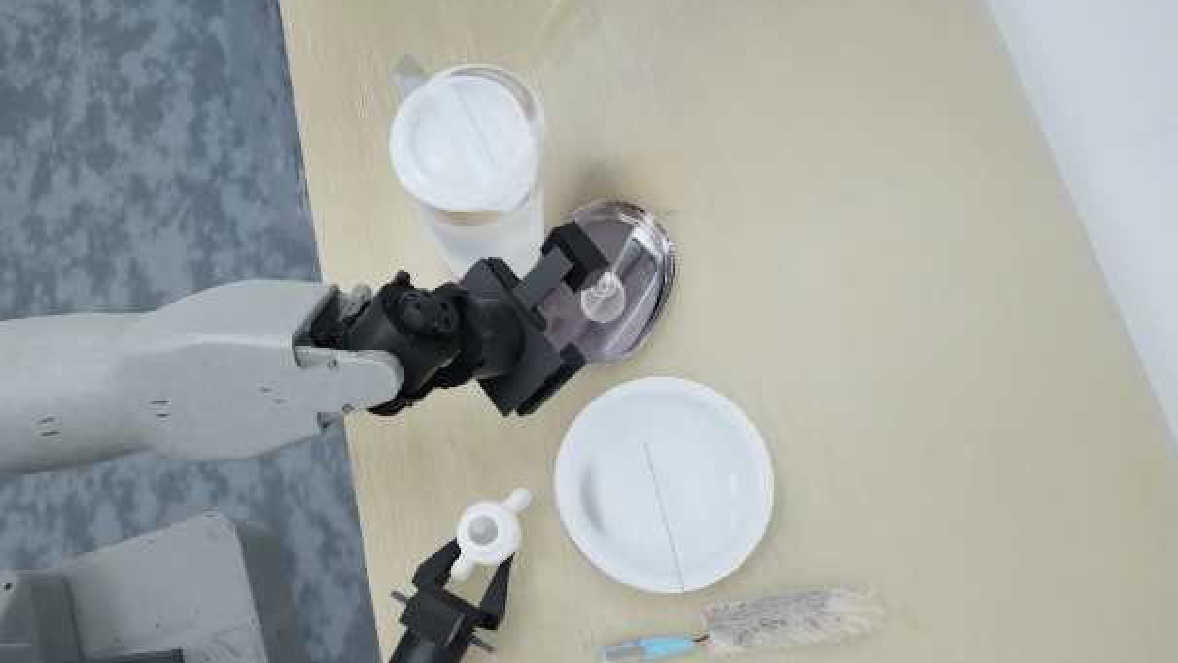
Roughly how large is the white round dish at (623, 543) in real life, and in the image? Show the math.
True size ~ 20.1 cm
Edges: (554, 485), (773, 485)
Size in the image = 773 - 554 = 219 px
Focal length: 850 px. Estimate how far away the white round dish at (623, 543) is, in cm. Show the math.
Distance from the camera = focal length * true size / size in the image = 850 * 20.1 / 219 = 78.0 cm
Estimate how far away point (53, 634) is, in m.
1.255
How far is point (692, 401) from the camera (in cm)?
81.4
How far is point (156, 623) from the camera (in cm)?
131.3
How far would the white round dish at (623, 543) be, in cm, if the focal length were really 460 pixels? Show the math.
Distance from the camera = focal length * true size / size in the image = 460 * 20.1 / 219 = 42.2 cm
